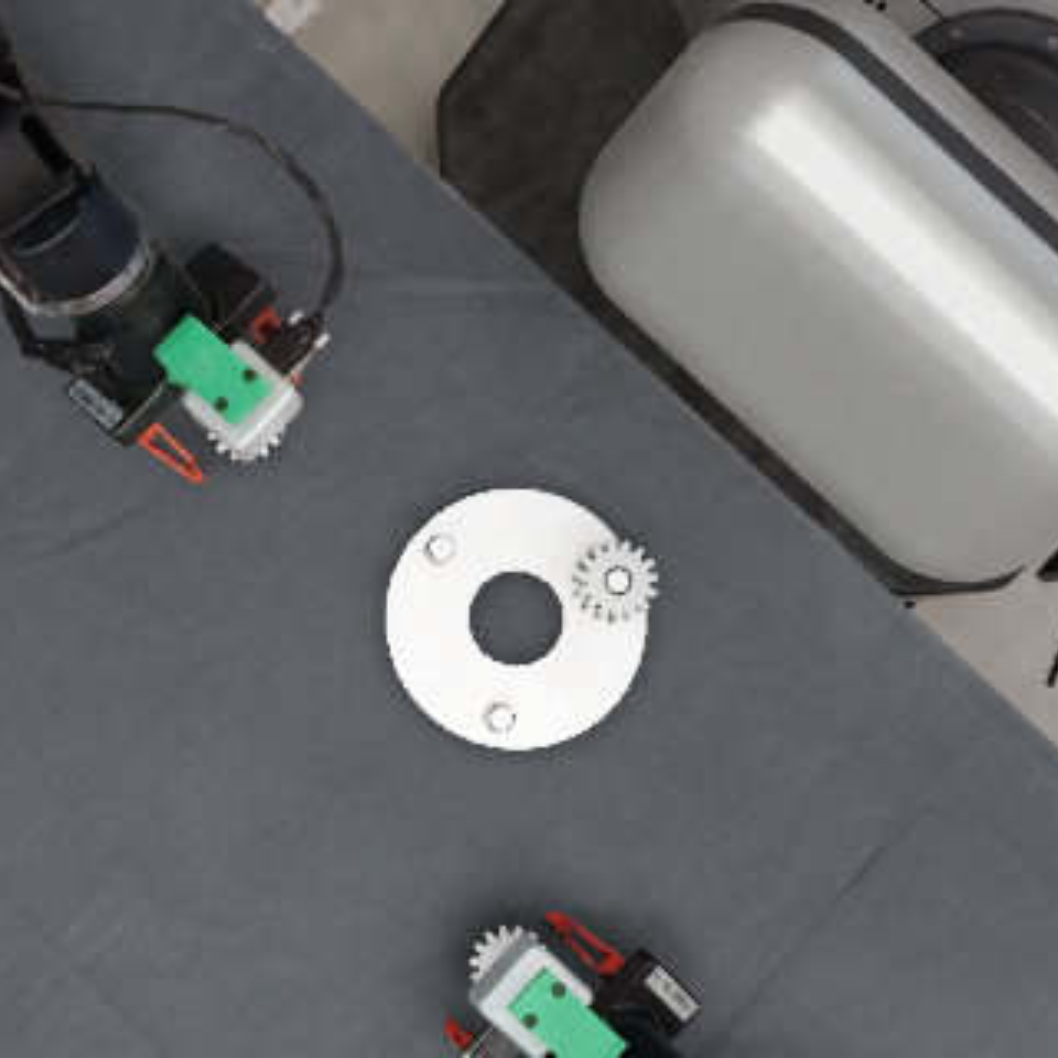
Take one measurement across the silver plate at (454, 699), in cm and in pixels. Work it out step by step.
True span ≈ 13.6 cm
Edges: (469, 499), (556, 743)
Span in the image = √((556 − 469)² + (743 − 499)²) = 259 px
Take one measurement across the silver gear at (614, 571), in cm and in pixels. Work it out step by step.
True span ≈ 4.3 cm
Edges: (614, 542), (614, 624)
Span in the image = 624 − 542 = 82 px
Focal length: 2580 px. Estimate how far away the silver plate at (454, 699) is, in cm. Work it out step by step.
Depth = focal length × true span / span in the image = 2580 × 13.6 / 259 = 135.5 cm
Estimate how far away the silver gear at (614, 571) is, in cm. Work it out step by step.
Depth = focal length × true span / span in the image = 2580 × 4.3 / 82 = 135.3 cm
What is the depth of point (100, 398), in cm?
127.2
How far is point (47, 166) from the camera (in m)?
1.139
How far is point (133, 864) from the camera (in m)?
1.357
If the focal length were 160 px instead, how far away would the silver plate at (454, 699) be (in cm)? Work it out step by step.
Depth = focal length × true span / span in the image = 160 × 13.6 / 259 = 8.4 cm
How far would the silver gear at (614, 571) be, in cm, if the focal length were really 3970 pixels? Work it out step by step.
Depth = focal length × true span / span in the image = 3970 × 4.3 / 82 = 208.2 cm
